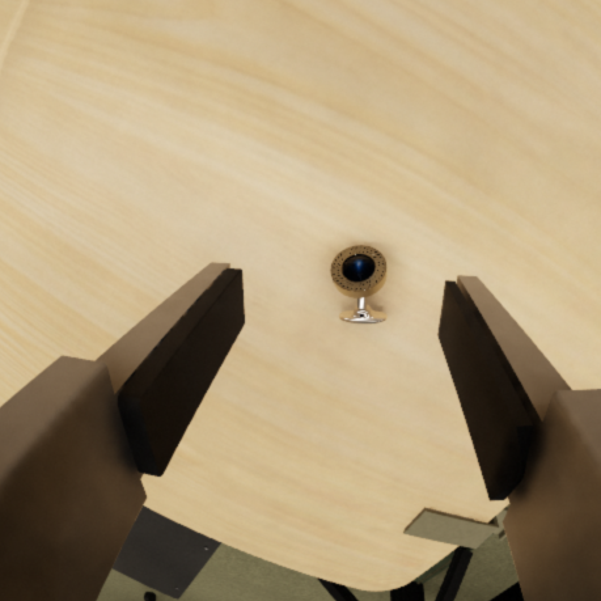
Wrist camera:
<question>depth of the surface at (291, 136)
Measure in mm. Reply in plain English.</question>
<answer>Looking through the camera, the surface at (291, 136) is about 127 millimetres away.</answer>
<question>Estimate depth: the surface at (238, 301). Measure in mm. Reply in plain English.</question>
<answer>In this image, the depth of the surface at (238, 301) is roughly 83 millimetres.</answer>
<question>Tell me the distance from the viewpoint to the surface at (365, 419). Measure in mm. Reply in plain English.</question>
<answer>The surface at (365, 419) appears at a camera distance of 166 millimetres.</answer>
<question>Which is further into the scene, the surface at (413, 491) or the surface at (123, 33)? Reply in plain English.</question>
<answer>Checking the surface at (413, 491) against the surface at (123, 33), the farther from the camera turns out to be the surface at (413, 491).</answer>
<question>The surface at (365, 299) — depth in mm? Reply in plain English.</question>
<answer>The distance from the camera to the surface at (365, 299) is 140 millimetres.</answer>
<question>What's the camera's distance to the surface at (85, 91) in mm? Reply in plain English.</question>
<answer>The distance between the lens and the surface at (85, 91) is 129 millimetres.</answer>
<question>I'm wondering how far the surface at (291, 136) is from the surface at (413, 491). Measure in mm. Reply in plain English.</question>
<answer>The actual distance between the surface at (413, 491) and the surface at (291, 136) is close to 161 millimetres.</answer>
